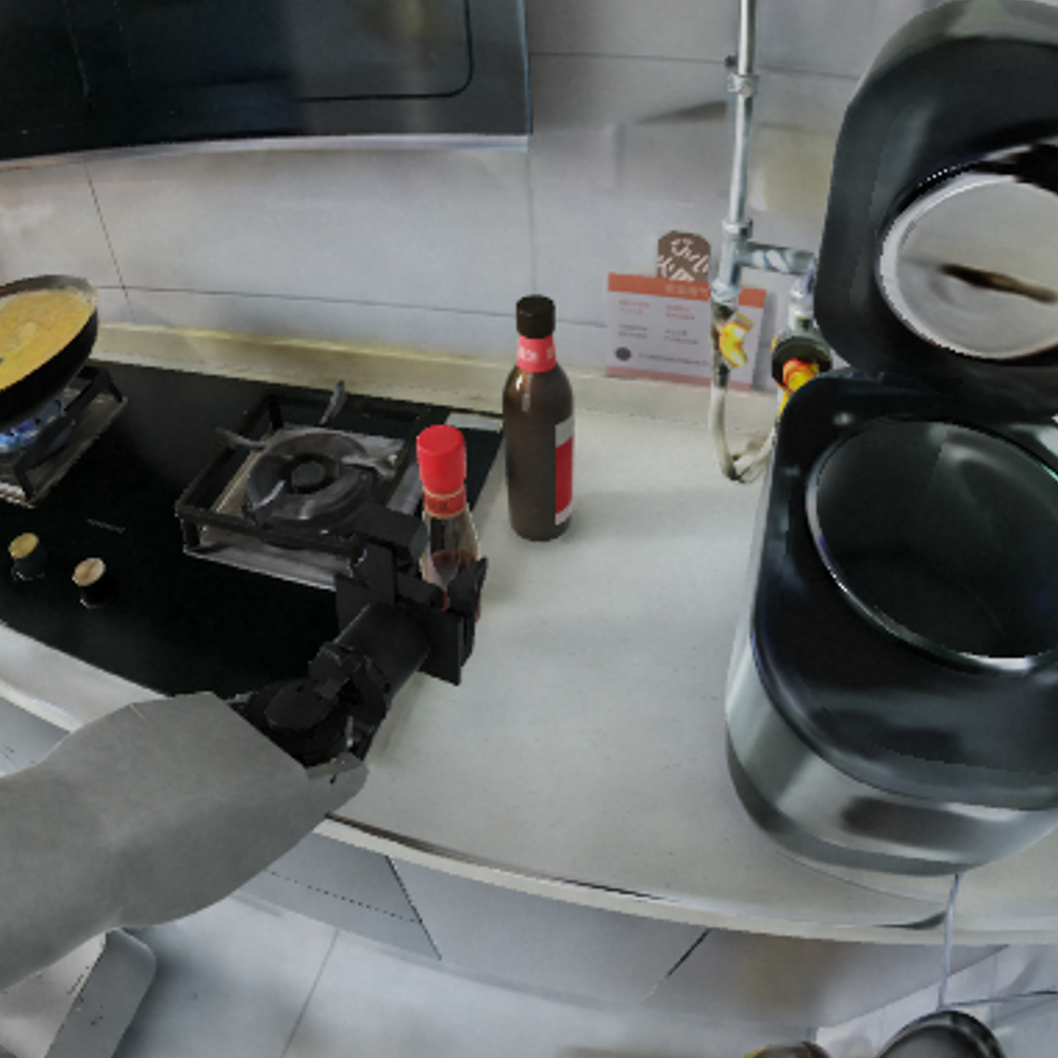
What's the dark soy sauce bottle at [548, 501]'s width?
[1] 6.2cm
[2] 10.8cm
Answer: [1]
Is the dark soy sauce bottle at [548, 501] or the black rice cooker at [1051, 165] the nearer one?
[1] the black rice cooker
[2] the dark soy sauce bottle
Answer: [1]
